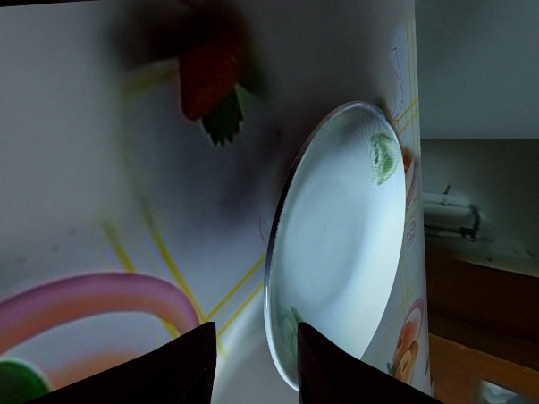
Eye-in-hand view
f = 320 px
The white plate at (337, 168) sits 12.4 centimeters from the gripper's fingertips.
Along where the gripper points, the separation between its tips and the surface at (290, 205) is 6.2 centimeters.
Relative to where the gripper currently aims, the surface at (290, 205) lies 1.4 centimeters to the right and 3.0 centimeters up.
In gripper coordinates, the offset from the fingertips to the surface at (304, 201) is 2.2 centimeters to the right, 2.7 centimeters up and 8.3 centimeters forward.
To be level with the surface at (336, 320), the gripper must still advance 10.2 centimeters.
I need to move sideways to line up with the surface at (336, 320), and the move is 4.7 centimeters to the right.
